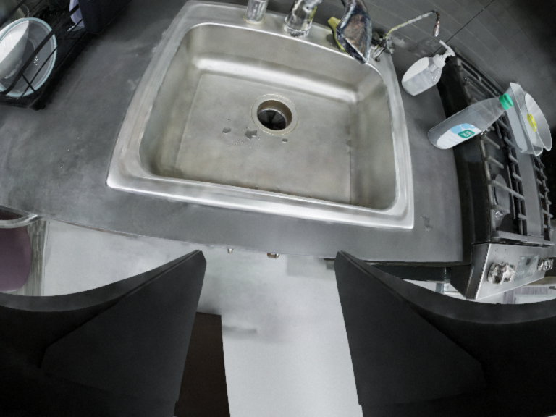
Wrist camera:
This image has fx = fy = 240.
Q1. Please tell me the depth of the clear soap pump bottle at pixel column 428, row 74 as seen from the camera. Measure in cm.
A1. It's 41.0 centimeters away.

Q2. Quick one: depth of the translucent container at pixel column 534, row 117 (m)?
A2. The camera is 0.472 meters from the translucent container at pixel column 534, row 117.

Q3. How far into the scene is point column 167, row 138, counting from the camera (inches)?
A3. Depth: 17.8 inches.

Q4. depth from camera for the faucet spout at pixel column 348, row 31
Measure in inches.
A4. Somewhere near 8.6 inches.

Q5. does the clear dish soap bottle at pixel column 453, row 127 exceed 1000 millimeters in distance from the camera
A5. no

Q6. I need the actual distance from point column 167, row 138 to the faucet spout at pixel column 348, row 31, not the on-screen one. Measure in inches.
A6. Somewhere around 15.5 inches.

